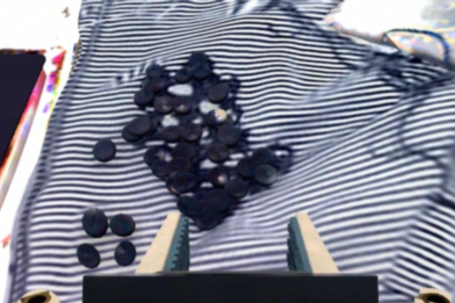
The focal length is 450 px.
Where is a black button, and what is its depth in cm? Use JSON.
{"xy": [105, 155], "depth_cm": 28.1}
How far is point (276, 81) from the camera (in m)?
0.303
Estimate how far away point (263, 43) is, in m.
0.324
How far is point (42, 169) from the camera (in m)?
0.286
